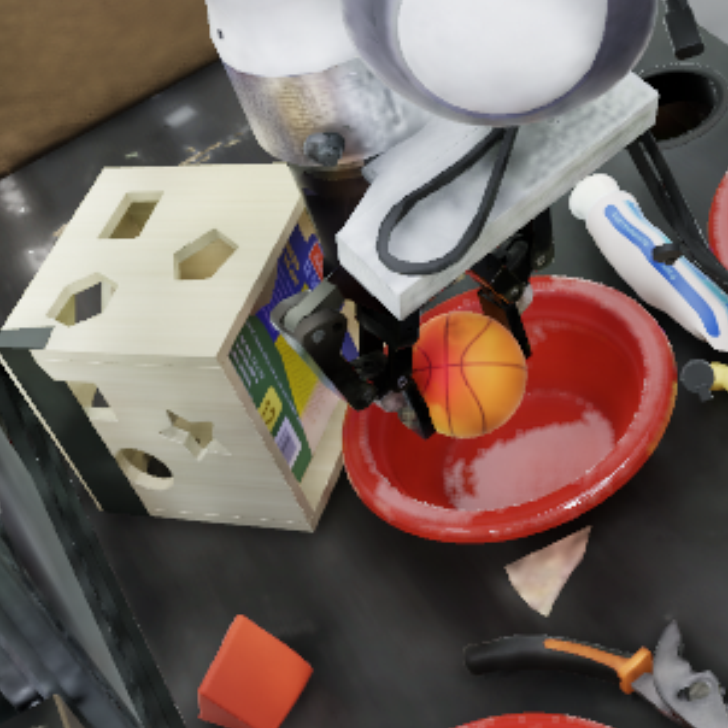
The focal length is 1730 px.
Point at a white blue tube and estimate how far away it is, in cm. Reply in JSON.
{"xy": [697, 297], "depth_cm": 91.4}
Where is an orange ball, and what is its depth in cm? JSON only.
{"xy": [451, 355], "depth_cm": 78.9}
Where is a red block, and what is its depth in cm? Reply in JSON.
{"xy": [254, 661], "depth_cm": 84.2}
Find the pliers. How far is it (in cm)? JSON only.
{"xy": [642, 673], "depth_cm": 78.9}
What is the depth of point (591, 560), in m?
0.856
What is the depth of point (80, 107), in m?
1.292
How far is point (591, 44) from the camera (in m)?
0.534
